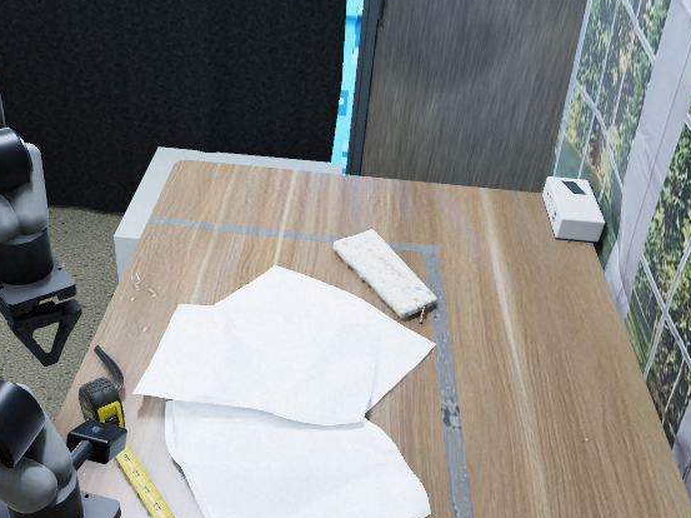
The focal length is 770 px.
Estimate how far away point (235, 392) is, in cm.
91.2
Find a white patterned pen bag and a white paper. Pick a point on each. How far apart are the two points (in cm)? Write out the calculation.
White patterned pen bag: at (375, 255), depth: about 116.8 cm
White paper: at (233, 360), depth: about 98.0 cm
Gap in the image plane: about 24.9 cm
Depth gap = 116.8 - 98.0 = 18.8 cm
Straight-line distance = sqrt(gap in the image plane^2 + depth gap^2) = sqrt(24.9^2 + 18.8^2) = 31.2 cm
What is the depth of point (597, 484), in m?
0.868
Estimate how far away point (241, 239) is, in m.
1.211
